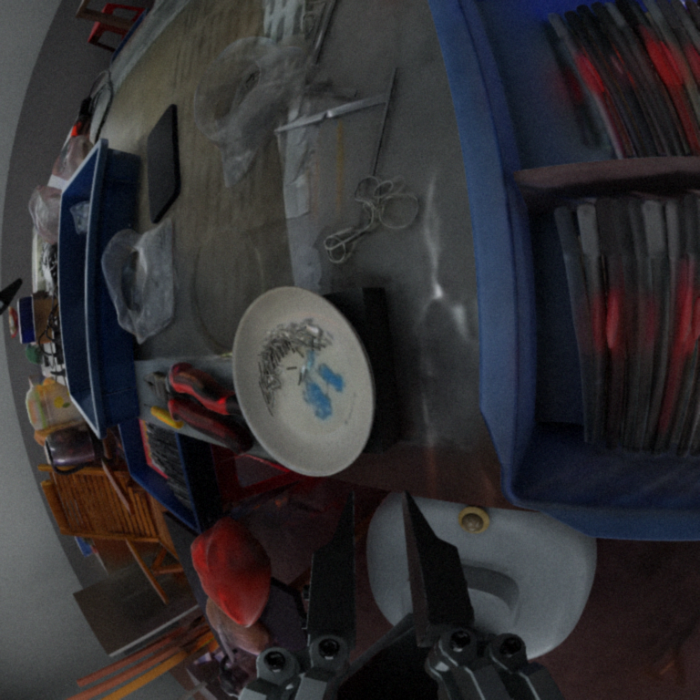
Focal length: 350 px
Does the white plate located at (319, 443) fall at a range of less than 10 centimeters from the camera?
no
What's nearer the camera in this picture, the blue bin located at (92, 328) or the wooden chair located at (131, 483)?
blue bin
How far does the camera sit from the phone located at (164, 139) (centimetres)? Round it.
35
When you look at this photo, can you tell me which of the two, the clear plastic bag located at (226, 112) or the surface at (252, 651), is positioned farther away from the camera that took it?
surface at (252, 651)
